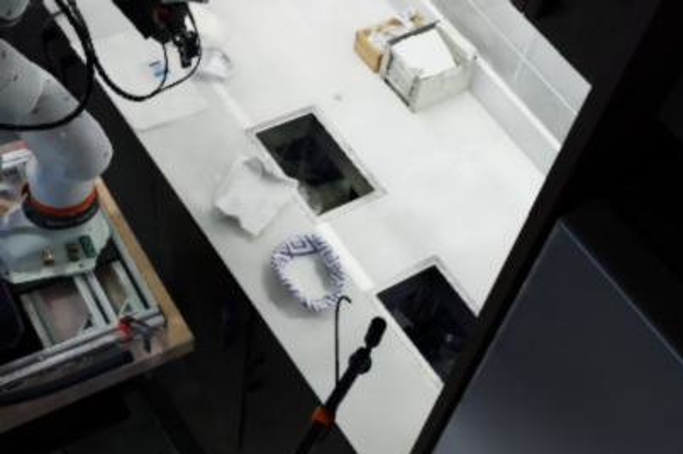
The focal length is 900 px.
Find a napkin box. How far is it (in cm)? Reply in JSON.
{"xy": [443, 92], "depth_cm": 209.6}
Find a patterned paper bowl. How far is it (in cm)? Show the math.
Position in the image: (312, 265)
Edges: (289, 287), (333, 252)
Size in pixels = √((333 - 289)² + (287 - 252)²) = 56 px
Actual size ≈ 11.5 cm
Distance = focal length · actual size / size in pixels = 900 · 11.5 / 56 = 184.8 cm
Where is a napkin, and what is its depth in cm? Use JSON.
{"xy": [410, 48], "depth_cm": 205.5}
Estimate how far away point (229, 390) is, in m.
2.163
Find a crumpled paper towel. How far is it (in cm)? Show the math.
Position in the image: (260, 200)
Edges: (223, 181), (276, 211)
Size in pixels = √((276 - 223)² + (211 - 181)²) = 61 px
Actual size ≈ 13.2 cm
Distance = focal length · actual size / size in pixels = 900 · 13.2 / 61 = 194.8 cm
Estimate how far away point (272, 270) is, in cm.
177.7
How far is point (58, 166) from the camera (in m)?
1.458
